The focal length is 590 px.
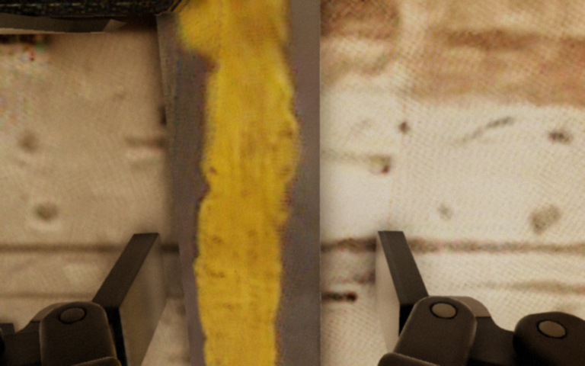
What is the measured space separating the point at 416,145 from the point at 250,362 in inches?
2.92

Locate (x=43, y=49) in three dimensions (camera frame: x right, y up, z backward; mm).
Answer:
(-59, 32, -141)

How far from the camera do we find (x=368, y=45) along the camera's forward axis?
0.140 metres

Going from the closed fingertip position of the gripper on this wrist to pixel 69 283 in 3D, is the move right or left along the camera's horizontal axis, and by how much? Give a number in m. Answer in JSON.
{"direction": "left", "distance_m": 0.055}

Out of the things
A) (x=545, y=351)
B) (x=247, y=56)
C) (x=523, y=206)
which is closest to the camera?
(x=545, y=351)

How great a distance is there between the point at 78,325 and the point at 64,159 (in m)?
0.056

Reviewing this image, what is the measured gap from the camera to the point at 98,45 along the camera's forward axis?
0.140 metres

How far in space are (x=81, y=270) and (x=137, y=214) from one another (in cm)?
2.4

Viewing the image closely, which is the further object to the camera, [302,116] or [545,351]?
[302,116]

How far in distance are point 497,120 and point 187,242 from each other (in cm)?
8.3

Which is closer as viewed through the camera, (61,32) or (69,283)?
(61,32)

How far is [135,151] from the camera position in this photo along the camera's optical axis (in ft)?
0.490

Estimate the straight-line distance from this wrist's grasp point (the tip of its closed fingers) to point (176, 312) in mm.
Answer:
31

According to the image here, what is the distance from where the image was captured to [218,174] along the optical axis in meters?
0.142

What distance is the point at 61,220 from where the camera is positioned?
156 mm

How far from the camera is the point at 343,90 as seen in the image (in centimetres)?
14.4

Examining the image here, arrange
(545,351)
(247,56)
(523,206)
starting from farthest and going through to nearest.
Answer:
(523,206) → (247,56) → (545,351)

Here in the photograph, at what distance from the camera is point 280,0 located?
0.128 metres

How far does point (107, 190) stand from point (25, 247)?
1.14 inches

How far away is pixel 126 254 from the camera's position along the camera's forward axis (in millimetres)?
145

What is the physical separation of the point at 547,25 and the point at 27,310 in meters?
0.155

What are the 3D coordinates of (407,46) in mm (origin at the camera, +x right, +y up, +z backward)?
(27, 33, -140)

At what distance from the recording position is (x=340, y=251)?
6.26 inches

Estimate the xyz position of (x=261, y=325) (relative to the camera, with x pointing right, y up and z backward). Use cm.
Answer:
(-0.8, -3.8, -15.8)

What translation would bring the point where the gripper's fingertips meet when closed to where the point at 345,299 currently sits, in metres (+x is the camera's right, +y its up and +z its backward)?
(0.021, -0.012, 0.000)
